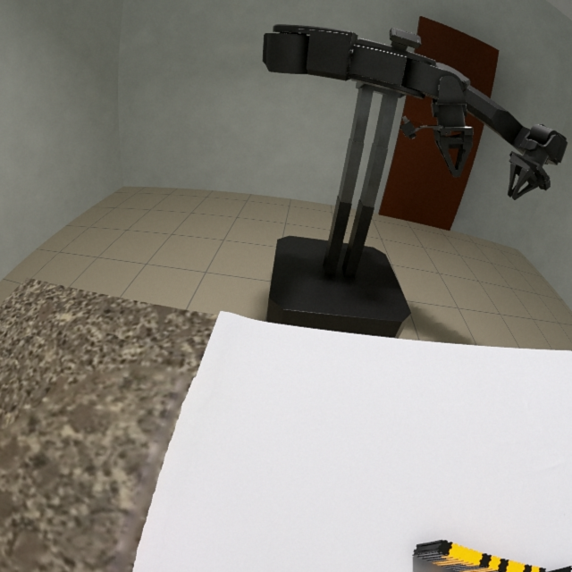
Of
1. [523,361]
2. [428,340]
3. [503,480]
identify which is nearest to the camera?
[503,480]

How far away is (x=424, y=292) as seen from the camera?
170.9cm

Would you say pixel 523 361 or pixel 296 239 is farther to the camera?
pixel 296 239

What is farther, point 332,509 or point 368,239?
point 368,239

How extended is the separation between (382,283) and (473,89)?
0.91 m

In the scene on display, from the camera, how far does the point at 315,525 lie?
98mm

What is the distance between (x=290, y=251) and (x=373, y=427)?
4.219 ft

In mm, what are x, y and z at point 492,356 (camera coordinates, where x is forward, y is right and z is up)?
(193, 175, -59)

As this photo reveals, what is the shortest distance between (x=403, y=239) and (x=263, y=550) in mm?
2520

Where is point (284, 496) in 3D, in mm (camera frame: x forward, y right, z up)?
(109, -1, -99)

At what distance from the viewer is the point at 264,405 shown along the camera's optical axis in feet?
0.49

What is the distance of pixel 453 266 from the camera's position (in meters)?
2.06

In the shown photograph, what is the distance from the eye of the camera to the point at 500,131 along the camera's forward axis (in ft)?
2.10

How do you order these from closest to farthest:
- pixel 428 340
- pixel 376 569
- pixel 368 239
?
pixel 376 569
pixel 428 340
pixel 368 239

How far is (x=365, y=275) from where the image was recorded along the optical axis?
4.302 ft

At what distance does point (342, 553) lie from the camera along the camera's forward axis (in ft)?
0.28

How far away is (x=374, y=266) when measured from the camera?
1386 mm

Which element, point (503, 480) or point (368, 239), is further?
point (368, 239)

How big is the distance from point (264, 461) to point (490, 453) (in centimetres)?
14.1

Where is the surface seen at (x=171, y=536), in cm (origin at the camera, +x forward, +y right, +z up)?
(8.3, -5.0, -10.9)

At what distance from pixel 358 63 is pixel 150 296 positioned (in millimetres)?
1389

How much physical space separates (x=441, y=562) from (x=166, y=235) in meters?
2.12

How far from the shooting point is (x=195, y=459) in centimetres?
11.6
